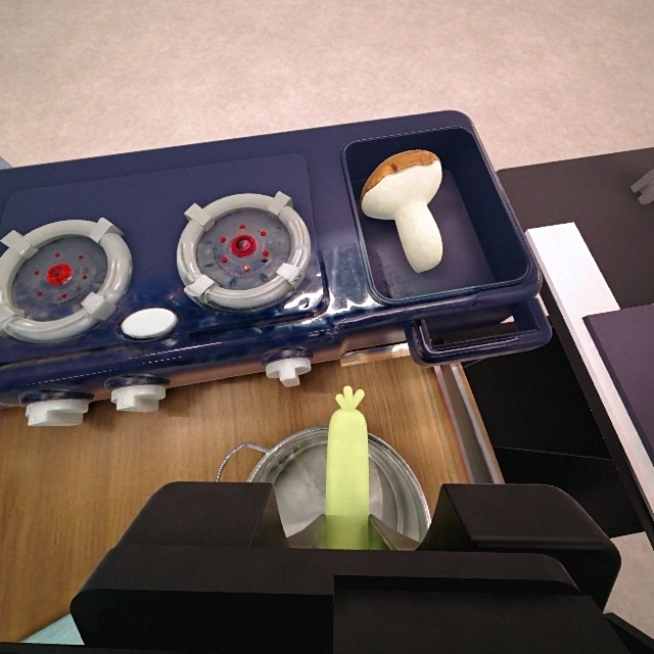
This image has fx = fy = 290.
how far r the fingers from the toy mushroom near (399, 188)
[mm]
194
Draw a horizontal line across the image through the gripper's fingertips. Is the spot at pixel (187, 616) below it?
yes
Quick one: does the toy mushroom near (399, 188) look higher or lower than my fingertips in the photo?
higher
